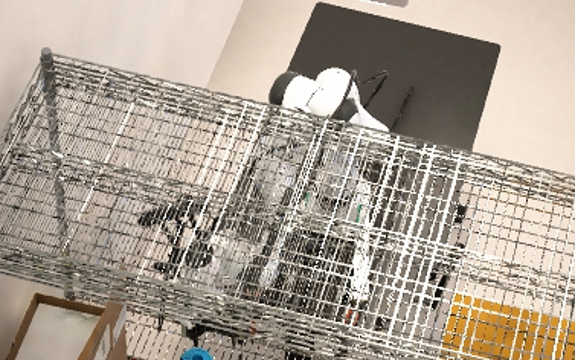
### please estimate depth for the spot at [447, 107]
15.6 ft.

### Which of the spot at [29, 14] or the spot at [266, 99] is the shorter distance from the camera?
The spot at [29, 14].

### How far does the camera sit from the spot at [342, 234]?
11.2 ft.

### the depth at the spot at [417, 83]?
15.8 ft.

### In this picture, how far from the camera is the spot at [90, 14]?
13.8 ft.

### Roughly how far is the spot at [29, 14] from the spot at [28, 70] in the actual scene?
0.5 ft.

